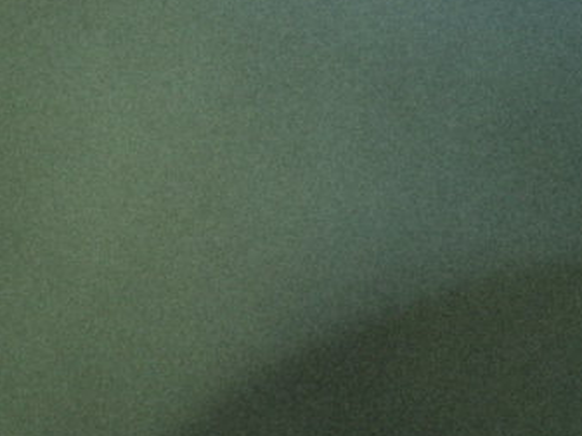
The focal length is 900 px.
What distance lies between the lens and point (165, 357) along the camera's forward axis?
12.7cm

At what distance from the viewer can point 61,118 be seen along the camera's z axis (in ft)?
0.318

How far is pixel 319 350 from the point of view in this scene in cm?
14.6

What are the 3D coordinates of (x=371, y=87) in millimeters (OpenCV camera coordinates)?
(10, -17, 114)

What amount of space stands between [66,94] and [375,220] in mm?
50

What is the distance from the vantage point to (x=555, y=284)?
0.392 feet

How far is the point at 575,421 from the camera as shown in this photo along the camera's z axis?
0.415 ft

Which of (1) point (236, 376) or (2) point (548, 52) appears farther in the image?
(1) point (236, 376)

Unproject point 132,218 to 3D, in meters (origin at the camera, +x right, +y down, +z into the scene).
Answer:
(-0.019, 0.000, 0.112)

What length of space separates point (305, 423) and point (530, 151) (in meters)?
0.069

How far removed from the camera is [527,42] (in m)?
0.103

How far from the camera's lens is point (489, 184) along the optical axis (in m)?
0.118

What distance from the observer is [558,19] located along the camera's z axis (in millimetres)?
99

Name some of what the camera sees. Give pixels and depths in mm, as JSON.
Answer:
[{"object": "paper cup", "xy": [262, 172], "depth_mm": 120}]

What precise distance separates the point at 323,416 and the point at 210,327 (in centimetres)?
3.5
